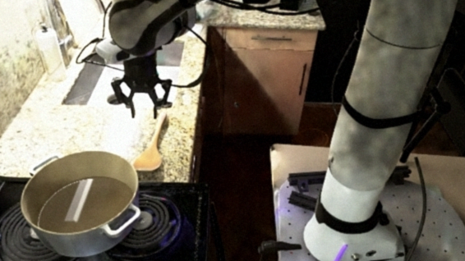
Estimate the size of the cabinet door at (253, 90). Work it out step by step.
Actual size: about 45.7 cm
Edge pixels: (224, 89), (305, 92)
Apparent size = sqrt((305 - 224)^2 + (92 - 89)^2) = 81 px
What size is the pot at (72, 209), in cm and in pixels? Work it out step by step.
Actual size: about 24.7 cm
Edge pixels: (21, 208), (138, 199)
Apparent size = sqrt((138 - 21)^2 + (208 - 199)^2) = 117 px
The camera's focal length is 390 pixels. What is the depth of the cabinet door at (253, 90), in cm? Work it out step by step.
Distance = focal length * actual size / apparent size = 390 * 45.7 / 81 = 220.0 cm
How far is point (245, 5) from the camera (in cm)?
64.3
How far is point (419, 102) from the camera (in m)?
0.587
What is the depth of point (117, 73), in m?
1.821
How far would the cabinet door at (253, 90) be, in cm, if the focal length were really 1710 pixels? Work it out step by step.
Distance = focal length * actual size / apparent size = 1710 * 45.7 / 81 = 964.8 cm
